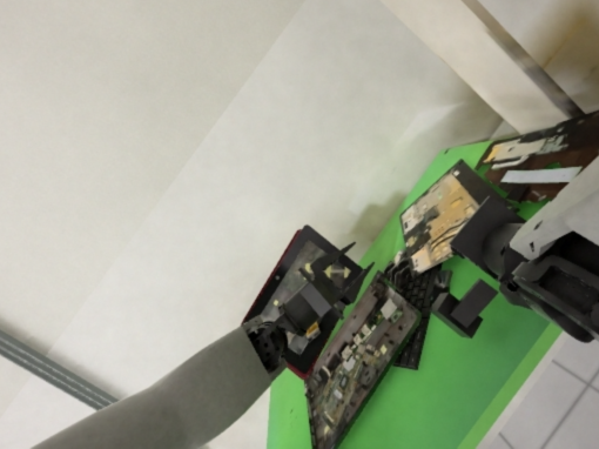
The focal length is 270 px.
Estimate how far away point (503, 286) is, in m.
0.22
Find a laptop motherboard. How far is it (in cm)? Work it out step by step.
Location: (345, 376)
Edges: (323, 418), (369, 345)
Size in pixels = √((369 - 323)² + (418 - 345)²) = 86 px
Physical size ≈ 14.4 cm
Depth = focal length × physical size / size in pixels = 270 × 14.4 / 86 = 45.2 cm
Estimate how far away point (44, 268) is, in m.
0.64
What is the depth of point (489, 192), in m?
0.44
